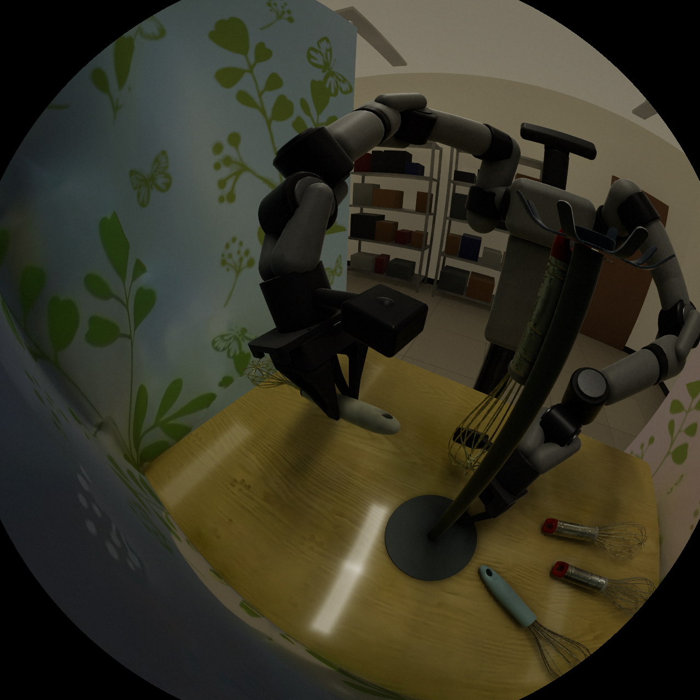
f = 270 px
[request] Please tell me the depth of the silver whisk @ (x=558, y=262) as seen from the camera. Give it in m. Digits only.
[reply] 0.118
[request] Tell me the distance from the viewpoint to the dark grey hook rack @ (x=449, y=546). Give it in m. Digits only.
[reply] 0.292
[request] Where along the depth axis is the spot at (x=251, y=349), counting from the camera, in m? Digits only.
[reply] 0.224
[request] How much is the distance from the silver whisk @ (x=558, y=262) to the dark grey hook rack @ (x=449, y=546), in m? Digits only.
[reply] 0.375
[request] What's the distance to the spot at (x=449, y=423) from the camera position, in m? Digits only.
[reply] 0.499
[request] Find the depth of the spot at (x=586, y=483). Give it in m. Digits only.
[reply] 0.341
